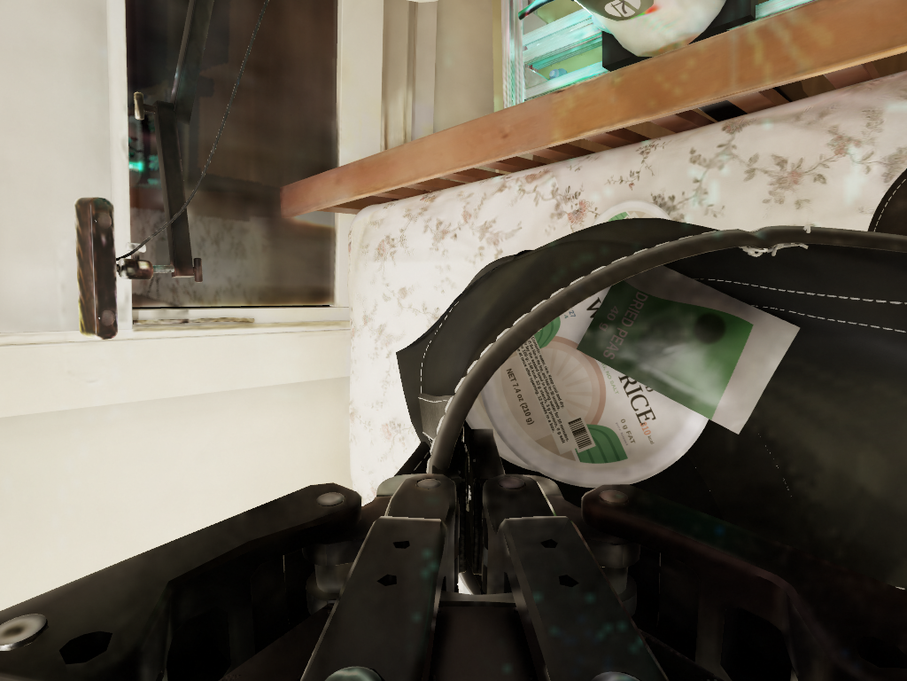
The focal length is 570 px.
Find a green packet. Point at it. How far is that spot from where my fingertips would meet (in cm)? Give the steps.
Where the fingertips would meet: pixel (465, 464), depth ~ 15.7 cm
Green packet: pixel (698, 322), depth ~ 31.3 cm
Ahead = object depth - fingertip depth = 31.3 - 15.7 = 15.6 cm
Right of the fingertips ~ 13.2 cm
Down from the fingertips ~ -4.4 cm
Distance = sqrt(ahead**2 + right**2 + down**2) = sqrt(15.6**2 + 13.2**2 + (-4.4)**2) = 20.9 cm
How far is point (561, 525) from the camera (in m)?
0.086
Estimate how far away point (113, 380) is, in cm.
102.3
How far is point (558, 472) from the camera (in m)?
0.334
